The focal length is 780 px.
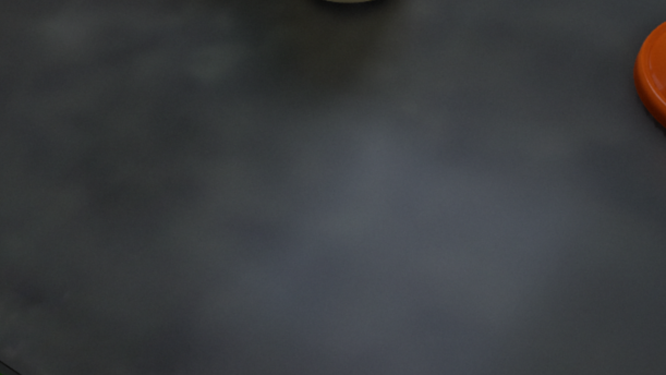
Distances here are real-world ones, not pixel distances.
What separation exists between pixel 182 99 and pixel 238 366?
136 millimetres

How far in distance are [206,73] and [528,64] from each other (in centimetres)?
15.2

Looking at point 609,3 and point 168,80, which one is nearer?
point 168,80

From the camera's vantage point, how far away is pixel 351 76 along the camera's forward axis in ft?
1.194

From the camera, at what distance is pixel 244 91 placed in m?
0.359

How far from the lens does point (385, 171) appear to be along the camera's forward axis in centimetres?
32.8

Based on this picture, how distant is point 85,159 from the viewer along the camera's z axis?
33.3 cm

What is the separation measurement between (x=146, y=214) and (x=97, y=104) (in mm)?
70

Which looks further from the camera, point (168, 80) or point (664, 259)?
point (168, 80)

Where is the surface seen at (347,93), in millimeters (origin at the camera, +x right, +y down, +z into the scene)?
(7, -43, 357)

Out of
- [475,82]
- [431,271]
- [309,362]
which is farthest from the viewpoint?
[475,82]

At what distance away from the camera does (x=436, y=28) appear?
0.385 metres

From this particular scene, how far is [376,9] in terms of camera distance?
15.53 inches

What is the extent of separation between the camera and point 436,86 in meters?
0.360

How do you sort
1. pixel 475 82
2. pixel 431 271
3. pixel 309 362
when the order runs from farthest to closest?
pixel 475 82
pixel 431 271
pixel 309 362

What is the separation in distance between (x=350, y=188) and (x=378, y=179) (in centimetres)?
1.3

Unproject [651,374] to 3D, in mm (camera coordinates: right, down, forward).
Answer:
(111, 65, 271)

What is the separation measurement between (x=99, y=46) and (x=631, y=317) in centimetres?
26.8

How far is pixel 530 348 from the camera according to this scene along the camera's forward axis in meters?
0.277

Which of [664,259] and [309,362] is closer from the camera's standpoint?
[309,362]

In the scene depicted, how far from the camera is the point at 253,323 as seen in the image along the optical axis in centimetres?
28.4

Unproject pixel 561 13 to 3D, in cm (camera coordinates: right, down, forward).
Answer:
(11.5, -8.8, 39.2)
